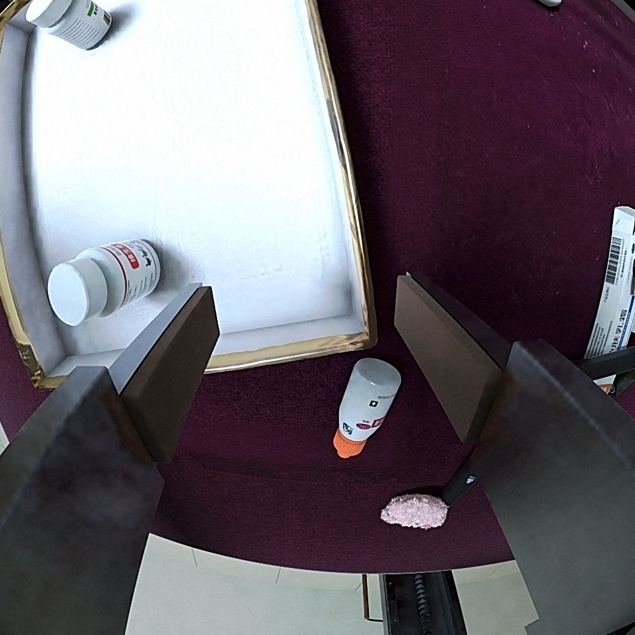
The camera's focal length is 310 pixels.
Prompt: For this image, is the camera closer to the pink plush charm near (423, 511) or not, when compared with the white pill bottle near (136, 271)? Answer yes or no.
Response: no

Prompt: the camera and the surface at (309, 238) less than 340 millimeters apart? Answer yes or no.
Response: yes

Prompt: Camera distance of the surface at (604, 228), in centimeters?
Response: 14.7 centimeters

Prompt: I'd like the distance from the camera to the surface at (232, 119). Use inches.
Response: 5.4 inches

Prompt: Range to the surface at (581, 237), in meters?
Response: 0.151 meters

